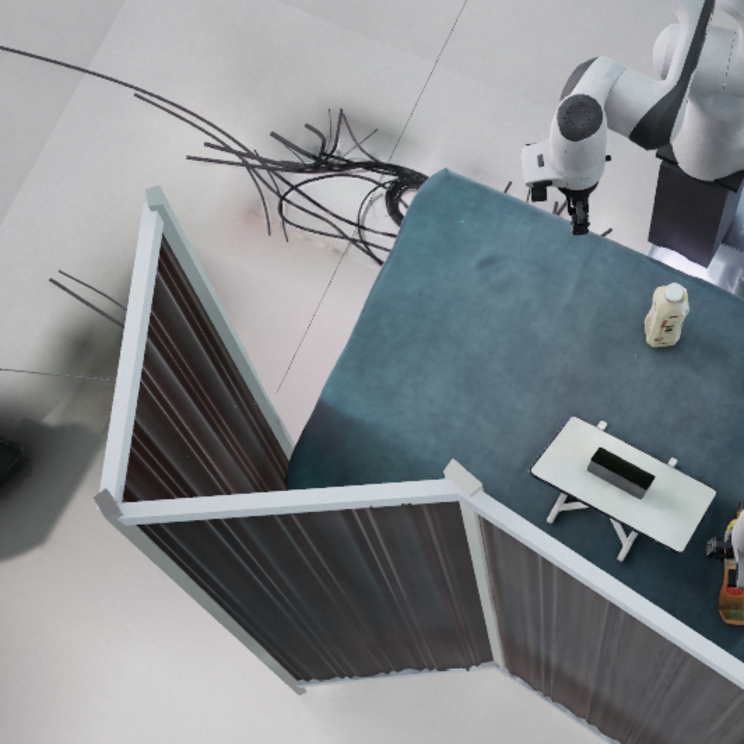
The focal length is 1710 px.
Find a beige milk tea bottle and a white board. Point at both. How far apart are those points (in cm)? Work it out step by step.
Beige milk tea bottle: pixel (669, 325), depth ≈ 303.8 cm
White board: pixel (567, 452), depth ≈ 299.8 cm
Difference in the image plane ≈ 29.2 cm
Depth difference = 303.8 - 299.8 = 4.0 cm
Total distance = √(difference in the image plane² + depth difference²) = √(29.2² + 4.0²) = 29.5 cm
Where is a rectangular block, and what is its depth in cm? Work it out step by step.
Pixel: (625, 473)
Edge pixels: (591, 457), (648, 488)
Size in the image = √((648 - 591)² + (488 - 457)²) = 65 px
True size ≈ 11.2 cm
Distance = focal length · true size / size in the image = 1710 · 11.2 / 65 = 294.6 cm
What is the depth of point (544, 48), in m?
4.129
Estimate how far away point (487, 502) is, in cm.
212.9
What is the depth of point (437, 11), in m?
4.169
